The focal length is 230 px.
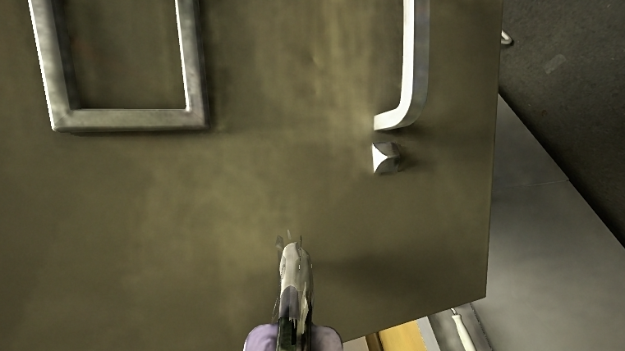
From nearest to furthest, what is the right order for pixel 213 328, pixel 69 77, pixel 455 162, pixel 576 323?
pixel 69 77
pixel 213 328
pixel 455 162
pixel 576 323

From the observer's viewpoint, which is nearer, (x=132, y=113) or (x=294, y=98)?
(x=132, y=113)

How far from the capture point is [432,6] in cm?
13.5

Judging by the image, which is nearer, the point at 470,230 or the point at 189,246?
the point at 189,246

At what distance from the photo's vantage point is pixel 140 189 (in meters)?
0.102

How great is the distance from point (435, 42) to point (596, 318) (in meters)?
0.857

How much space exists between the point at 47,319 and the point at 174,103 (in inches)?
4.09

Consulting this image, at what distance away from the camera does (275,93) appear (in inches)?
4.51

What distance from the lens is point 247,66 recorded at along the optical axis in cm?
10.9

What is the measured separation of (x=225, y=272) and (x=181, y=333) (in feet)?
0.114

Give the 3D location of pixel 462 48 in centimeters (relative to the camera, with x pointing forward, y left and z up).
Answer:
(14.5, -9.3, 7.8)

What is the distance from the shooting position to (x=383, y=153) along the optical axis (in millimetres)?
129

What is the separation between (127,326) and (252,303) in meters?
0.055

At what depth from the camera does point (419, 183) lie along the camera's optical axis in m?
0.147

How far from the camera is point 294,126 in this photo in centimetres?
11.9

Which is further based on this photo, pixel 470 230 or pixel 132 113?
pixel 470 230

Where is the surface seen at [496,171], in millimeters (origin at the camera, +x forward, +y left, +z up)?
(751, -589, 12)

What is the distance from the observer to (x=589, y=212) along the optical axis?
751 mm

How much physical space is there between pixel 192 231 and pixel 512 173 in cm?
96.4

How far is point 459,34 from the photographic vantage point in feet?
0.469

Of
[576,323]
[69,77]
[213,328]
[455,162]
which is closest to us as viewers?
[69,77]

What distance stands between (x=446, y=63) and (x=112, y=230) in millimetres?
195

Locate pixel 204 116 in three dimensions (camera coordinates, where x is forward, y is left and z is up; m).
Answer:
(0.103, 0.047, 0.026)
